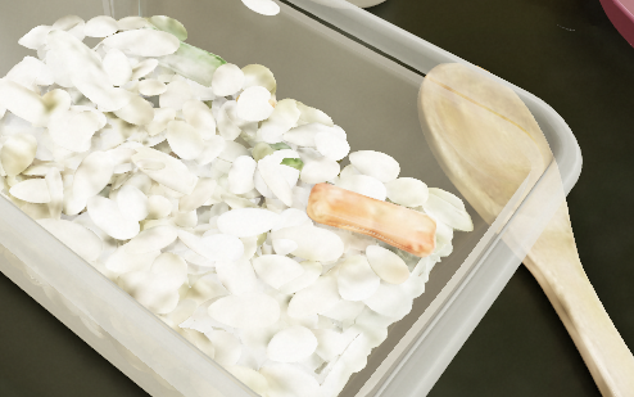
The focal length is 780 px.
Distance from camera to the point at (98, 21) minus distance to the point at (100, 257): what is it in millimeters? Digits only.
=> 46
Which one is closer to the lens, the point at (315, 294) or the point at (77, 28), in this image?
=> point at (315, 294)
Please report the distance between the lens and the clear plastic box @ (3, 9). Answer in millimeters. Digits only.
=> 238
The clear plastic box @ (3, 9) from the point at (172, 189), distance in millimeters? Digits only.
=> 84
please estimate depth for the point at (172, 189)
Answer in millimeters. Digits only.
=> 228
